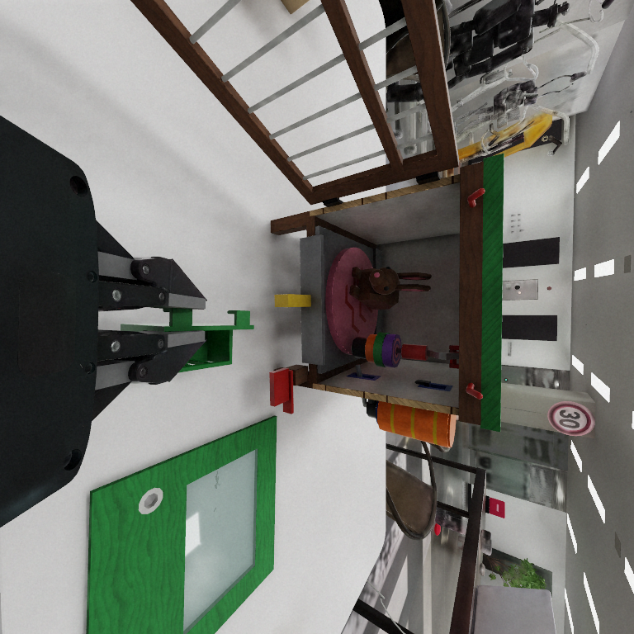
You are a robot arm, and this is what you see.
**Question:** Would you say the point at column 163, row 445 or the red grey hooked rod at pixel column 422, row 349 is farther from the camera?
**Answer:** The red grey hooked rod at pixel column 422, row 349.

**Question:** From this vantage point, how far off is the panel at pixel column 190, row 523? Report lengths in centimetres. No need to be exact.
**Answer:** About 23 centimetres.

**Question:** If you stretched a string from the chair at pixel column 418, row 515 straight to the rabbit at pixel column 372, row 291, how long would it be? Report lengths in centimetres. No need to be exact.
**Answer:** About 152 centimetres.

**Question:** What is the distance between the camera and the point at column 86, row 205? Report lengths in centimetres. No need to be exact.
**Answer:** About 7 centimetres.

